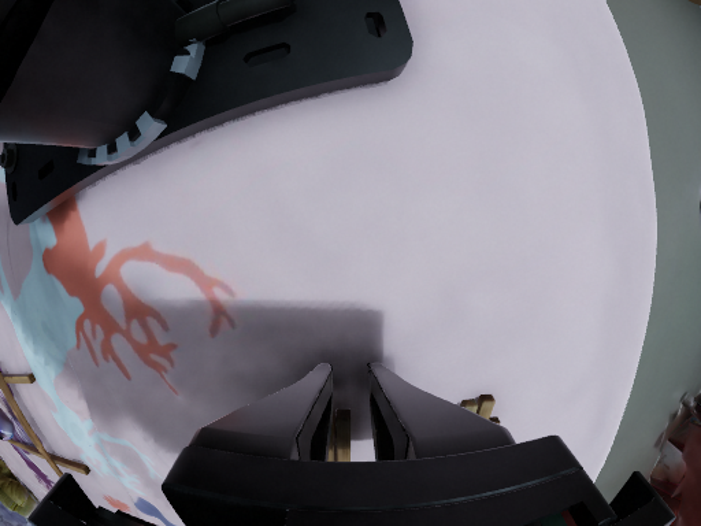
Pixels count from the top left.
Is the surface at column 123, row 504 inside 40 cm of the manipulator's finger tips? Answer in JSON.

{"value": true}

